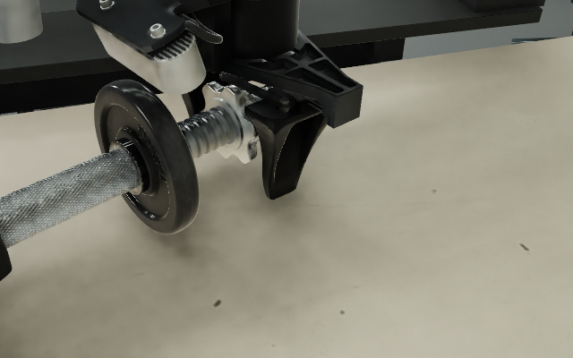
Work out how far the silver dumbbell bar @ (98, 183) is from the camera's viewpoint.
around 37.1 cm
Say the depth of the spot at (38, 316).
around 36.6 cm
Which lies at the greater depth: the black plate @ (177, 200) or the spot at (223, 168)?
the spot at (223, 168)
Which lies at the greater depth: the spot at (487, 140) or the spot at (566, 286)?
the spot at (487, 140)
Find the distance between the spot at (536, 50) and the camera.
around 62.2 cm
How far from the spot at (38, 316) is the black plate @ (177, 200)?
around 9.5 cm
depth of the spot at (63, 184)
around 36.2 cm
